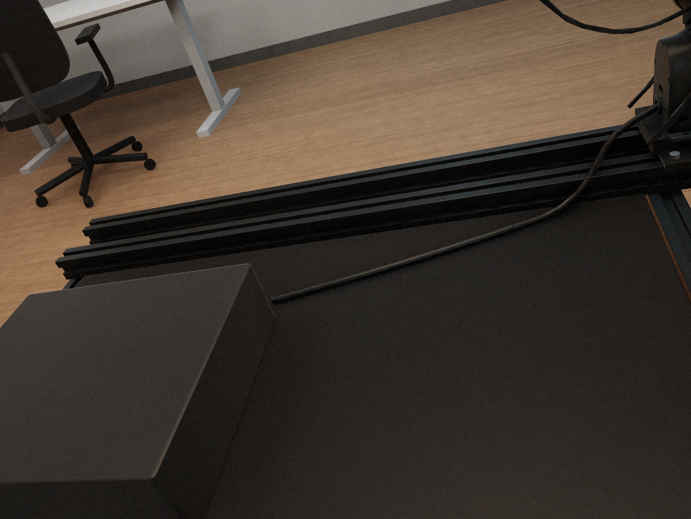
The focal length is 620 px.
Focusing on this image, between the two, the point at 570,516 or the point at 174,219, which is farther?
the point at 174,219

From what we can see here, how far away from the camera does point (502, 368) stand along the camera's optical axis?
48.0 cm

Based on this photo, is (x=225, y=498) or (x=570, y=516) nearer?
(x=570, y=516)

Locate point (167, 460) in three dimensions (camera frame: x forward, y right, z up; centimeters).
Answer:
(41.2, -11.9, -13.4)

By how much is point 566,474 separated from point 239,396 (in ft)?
0.860

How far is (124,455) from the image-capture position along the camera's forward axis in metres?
0.420

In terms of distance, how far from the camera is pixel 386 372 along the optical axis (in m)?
0.511

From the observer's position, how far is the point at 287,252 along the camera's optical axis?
70.7 centimetres

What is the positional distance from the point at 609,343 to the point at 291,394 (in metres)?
0.257

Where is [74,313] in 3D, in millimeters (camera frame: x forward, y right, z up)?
(591, -258, -51)

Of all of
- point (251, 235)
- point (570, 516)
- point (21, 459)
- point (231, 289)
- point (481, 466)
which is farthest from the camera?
point (251, 235)

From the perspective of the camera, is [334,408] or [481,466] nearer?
[481,466]

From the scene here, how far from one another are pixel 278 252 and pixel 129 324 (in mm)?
211

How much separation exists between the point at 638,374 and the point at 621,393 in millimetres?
22

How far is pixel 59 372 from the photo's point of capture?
1.705 ft

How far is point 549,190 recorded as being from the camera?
629 mm

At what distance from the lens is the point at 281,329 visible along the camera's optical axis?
1.956 ft

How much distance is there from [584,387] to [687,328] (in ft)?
0.311

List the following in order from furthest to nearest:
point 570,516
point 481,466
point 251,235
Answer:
point 251,235, point 481,466, point 570,516

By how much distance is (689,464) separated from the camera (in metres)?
0.378

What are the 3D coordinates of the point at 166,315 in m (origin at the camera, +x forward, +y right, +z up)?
(0.544, -0.157, -0.049)

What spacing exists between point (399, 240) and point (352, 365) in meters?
0.181

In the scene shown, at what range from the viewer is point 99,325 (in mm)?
561
